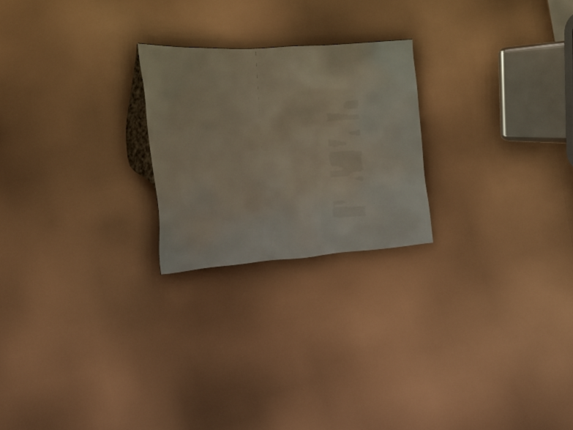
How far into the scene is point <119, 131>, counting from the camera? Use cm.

The scene depth at point <119, 131> is 22.2 centimetres.

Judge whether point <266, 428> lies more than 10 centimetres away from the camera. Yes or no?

yes

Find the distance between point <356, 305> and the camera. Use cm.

In this image, the depth of point <356, 305> is roughly 21.6 centimetres.

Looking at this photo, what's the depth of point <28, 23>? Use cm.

The camera sees point <28, 23> at a depth of 22.5 centimetres.

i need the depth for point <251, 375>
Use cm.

The camera is separated from point <251, 375> by 21.4 centimetres.

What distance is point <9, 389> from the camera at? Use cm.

Point <9, 389> lies at roughly 21.4 centimetres from the camera.

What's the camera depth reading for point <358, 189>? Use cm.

In camera coordinates, point <358, 189> has a depth of 21.8 centimetres.

